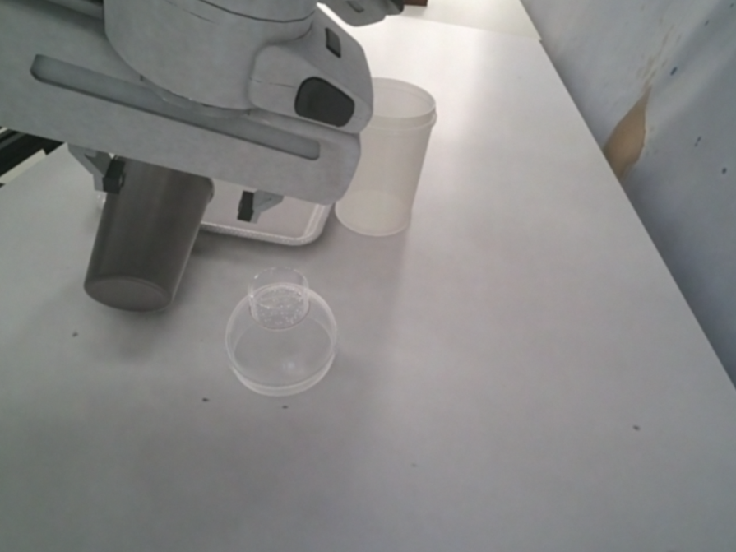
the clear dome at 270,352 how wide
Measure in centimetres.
Just about 8.3 cm.
